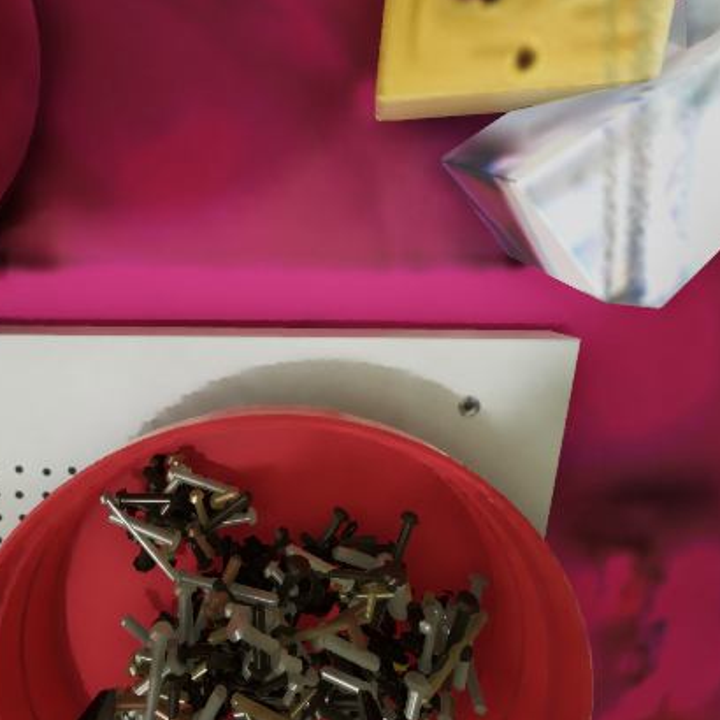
* **the surface at (309, 455) to the surface at (28, 422) dist (cm):** 7.0
* **the surface at (162, 515) distance to camera (cm):** 9.6
* **the surface at (313, 701) range from camera (cm):** 10.8
* **the surface at (28, 422) camera distance (cm):** 9.5
